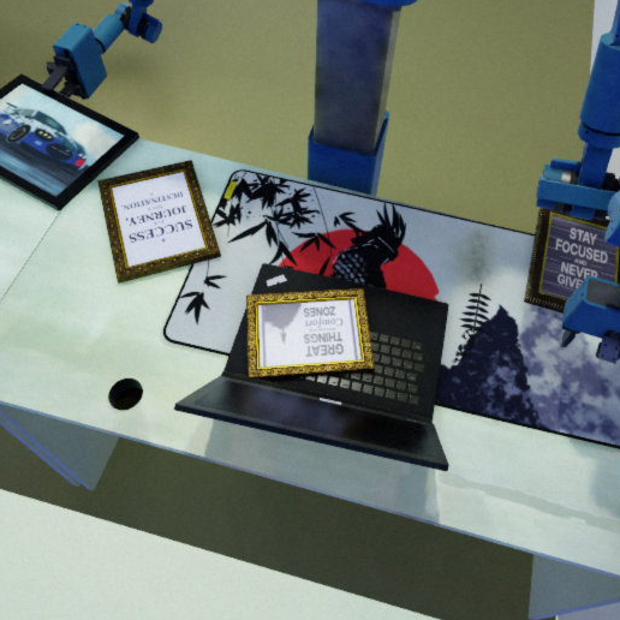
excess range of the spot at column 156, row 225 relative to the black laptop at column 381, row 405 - 0.177 m
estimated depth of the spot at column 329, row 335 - 1.073 m
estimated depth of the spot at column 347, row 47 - 1.009 m
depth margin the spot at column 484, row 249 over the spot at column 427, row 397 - 0.165 m
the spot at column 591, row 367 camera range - 1.079 m
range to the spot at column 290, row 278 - 1.135 m
